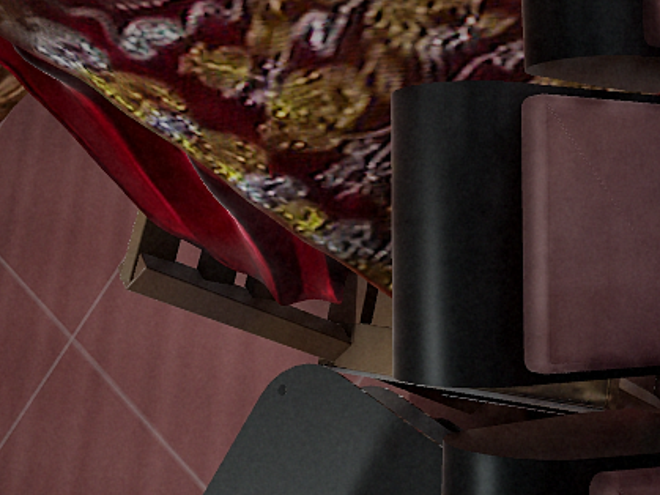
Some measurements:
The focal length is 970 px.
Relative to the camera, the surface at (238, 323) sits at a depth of 102.1 centimeters.
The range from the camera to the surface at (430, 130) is 8.2 centimeters.
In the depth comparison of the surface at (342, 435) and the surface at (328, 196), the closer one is the surface at (328, 196).
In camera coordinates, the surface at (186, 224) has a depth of 52.8 centimeters.
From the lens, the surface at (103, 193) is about 201.5 centimeters away.
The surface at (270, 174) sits 44.4 centimeters from the camera.
